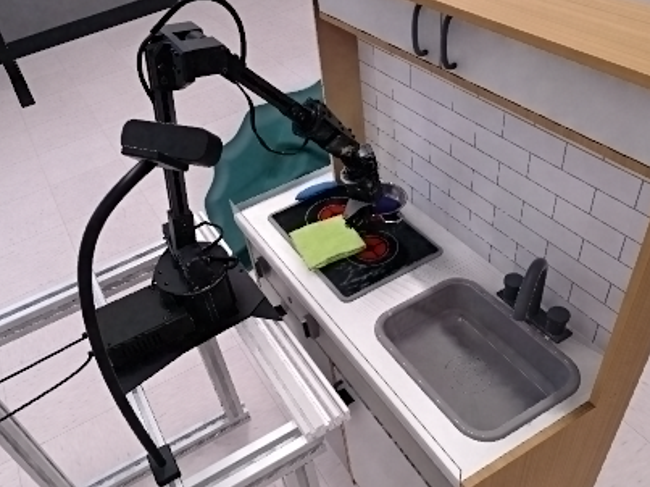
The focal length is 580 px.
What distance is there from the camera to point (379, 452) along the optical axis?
90.8cm

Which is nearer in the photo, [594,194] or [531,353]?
[594,194]

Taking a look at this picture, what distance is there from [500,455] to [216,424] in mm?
802

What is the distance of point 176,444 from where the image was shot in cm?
129.5

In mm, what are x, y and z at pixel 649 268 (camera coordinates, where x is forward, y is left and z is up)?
(564, -304, -25)

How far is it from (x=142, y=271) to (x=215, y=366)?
0.320 metres

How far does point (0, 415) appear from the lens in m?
0.975

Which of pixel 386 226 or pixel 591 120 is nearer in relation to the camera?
pixel 591 120

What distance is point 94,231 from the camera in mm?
455

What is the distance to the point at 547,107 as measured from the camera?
23.48 inches

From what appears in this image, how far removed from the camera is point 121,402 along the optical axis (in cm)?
54.9

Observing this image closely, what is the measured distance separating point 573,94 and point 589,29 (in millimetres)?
63

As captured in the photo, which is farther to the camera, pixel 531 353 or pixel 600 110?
pixel 531 353

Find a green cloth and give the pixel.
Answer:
(336, 241)

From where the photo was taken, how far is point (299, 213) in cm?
106.3

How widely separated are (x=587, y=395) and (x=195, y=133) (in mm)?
565

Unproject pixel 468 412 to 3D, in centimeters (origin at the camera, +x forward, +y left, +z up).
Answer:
(77.9, -19.2, -22.7)

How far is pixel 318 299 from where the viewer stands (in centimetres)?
89.8
